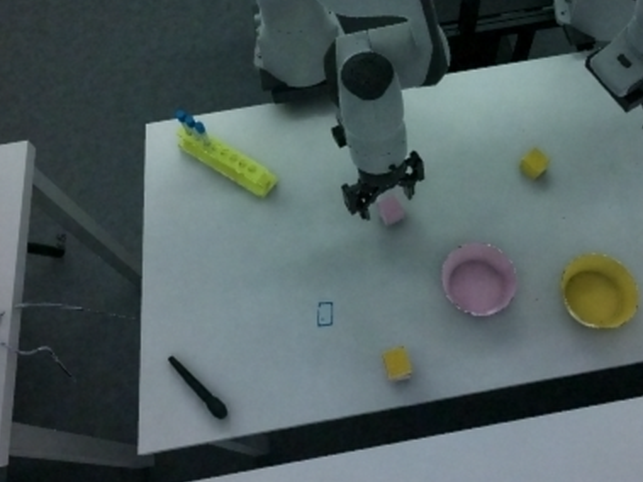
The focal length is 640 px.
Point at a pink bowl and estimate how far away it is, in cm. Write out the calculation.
Location: (491, 285)
Edge pixels: (462, 246), (495, 311)
Apparent span = sqrt((495 - 462)^2 + (311 - 246)^2) = 73 px
True span ≈ 11.5 cm
Distance = focal length * true span / apparent span = 640 * 11.5 / 73 = 100.8 cm
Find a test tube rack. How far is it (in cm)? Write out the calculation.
Location: (245, 167)
Edge pixels: (178, 130), (271, 187)
Apparent span = sqrt((271 - 178)^2 + (187 - 130)^2) = 109 px
True span ≈ 20.3 cm
Distance = focal length * true span / apparent span = 640 * 20.3 / 109 = 119.2 cm
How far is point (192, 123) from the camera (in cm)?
111.0
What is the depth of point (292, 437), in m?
1.661
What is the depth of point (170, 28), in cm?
233.5
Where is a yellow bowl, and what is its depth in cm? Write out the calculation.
Location: (584, 282)
Edge pixels: (599, 255), (599, 327)
Apparent span = 327 - 255 = 72 px
True span ≈ 11.4 cm
Distance = focal length * true span / apparent span = 640 * 11.4 / 72 = 101.3 cm
